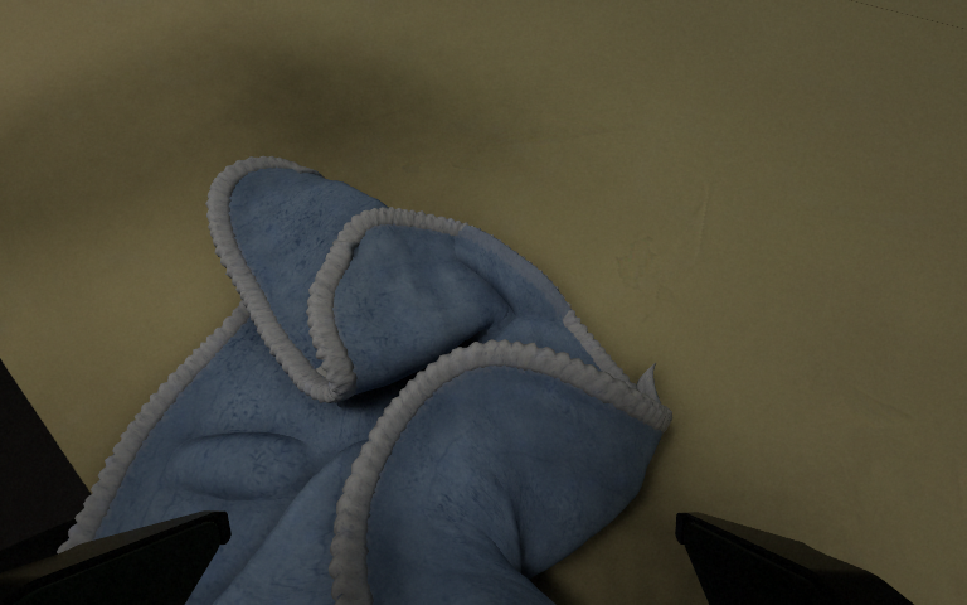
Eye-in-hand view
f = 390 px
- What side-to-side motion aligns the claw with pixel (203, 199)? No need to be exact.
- Left: 17 cm.
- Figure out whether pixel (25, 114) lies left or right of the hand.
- Left.
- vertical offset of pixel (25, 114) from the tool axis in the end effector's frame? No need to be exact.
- Up: 15 cm.
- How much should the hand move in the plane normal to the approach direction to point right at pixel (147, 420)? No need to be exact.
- Left: 13 cm, then down: 2 cm.
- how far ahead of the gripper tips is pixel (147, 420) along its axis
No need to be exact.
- 8 cm.
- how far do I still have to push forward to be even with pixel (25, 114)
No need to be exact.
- 24 cm.
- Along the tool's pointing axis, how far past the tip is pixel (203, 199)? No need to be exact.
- 18 cm.
